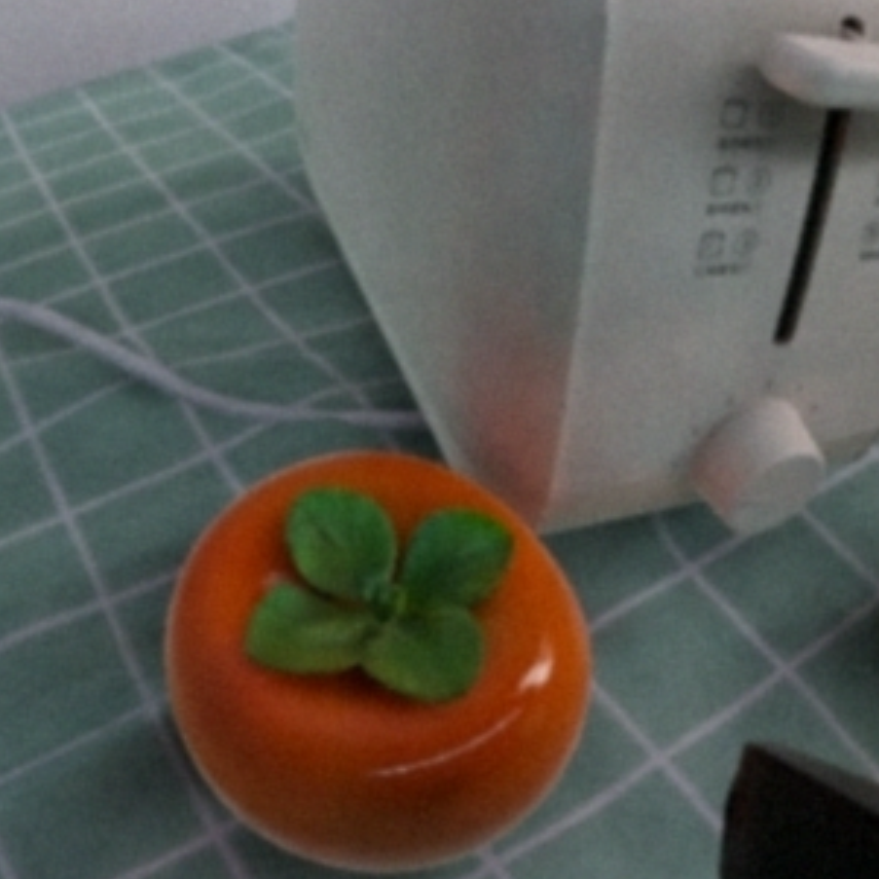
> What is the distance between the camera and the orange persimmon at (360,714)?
5.6 inches
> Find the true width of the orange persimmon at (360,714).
3.1 inches
